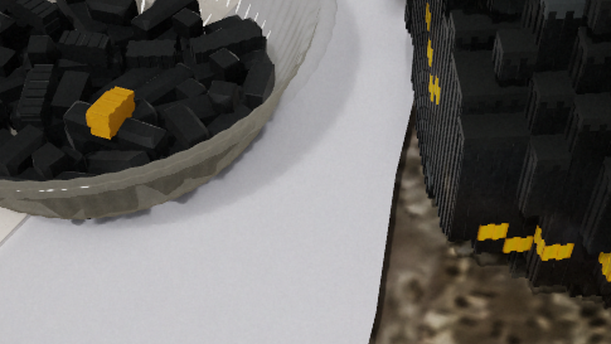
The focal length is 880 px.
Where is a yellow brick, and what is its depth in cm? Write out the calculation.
Location: (100, 114)
Opposite edges: (90, 132), (132, 90)
Span in pixels = √((132 - 90)² + (132 - 90)²) = 59 px
Physical span ≈ 1.7 cm
Depth = focal length × physical span / span in pixels = 880 × 1.7 / 59 = 25.4 cm
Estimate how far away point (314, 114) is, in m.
0.278
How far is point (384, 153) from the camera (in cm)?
26.3
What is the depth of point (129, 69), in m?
0.272
